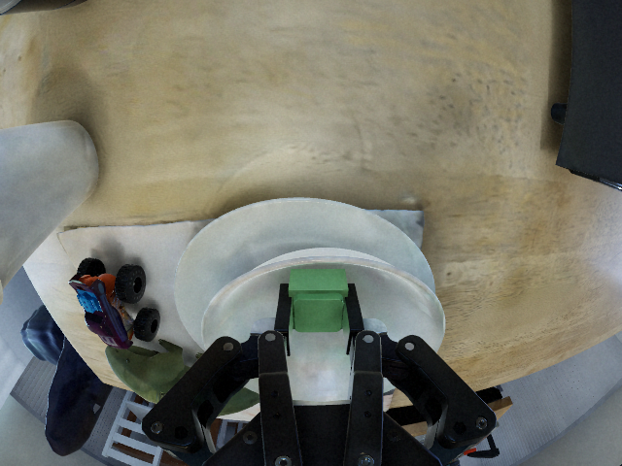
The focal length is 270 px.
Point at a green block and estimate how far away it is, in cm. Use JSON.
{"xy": [325, 299], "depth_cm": 13.8}
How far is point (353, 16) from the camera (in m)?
0.104
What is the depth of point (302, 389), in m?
0.179
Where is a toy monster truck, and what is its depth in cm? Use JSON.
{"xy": [129, 279], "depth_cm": 15.3}
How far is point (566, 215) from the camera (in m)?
0.153
